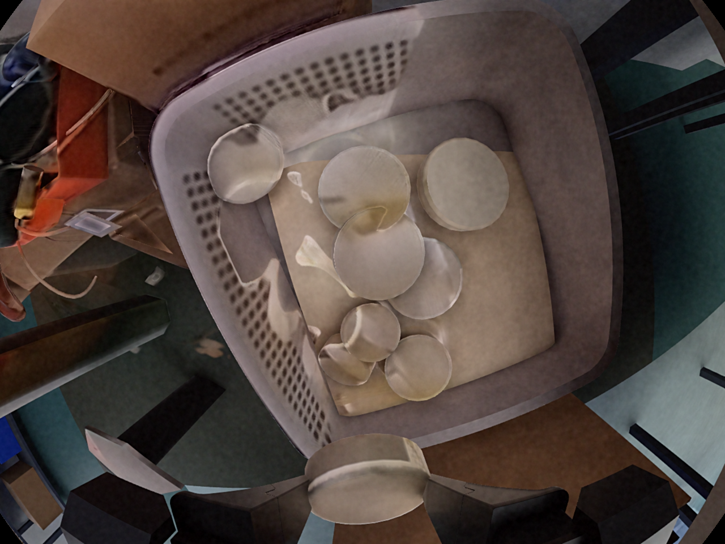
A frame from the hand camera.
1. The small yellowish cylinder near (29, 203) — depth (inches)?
5.6 in
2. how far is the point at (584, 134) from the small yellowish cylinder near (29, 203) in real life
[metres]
0.469 m
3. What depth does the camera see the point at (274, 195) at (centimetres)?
27.5 cm
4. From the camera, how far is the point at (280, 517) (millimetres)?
77 mm
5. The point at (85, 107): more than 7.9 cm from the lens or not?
Yes
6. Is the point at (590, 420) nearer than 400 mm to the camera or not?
Yes
